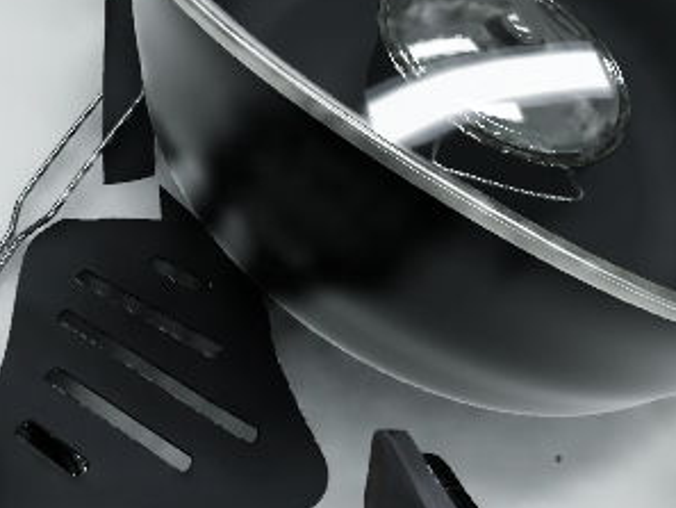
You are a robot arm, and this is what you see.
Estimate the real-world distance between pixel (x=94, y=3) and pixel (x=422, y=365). Best guess: 20cm.
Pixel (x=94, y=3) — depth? It's about 23cm away.
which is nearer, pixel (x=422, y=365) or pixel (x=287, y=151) I'd say pixel (x=287, y=151).
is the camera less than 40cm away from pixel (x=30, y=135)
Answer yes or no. yes
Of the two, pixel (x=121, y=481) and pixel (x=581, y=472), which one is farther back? Pixel (x=581, y=472).
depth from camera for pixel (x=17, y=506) I'd say 10cm.
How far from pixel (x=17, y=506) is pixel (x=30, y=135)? Somewhere around 14cm.
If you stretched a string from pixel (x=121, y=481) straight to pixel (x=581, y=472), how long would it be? My estimate is 15cm.
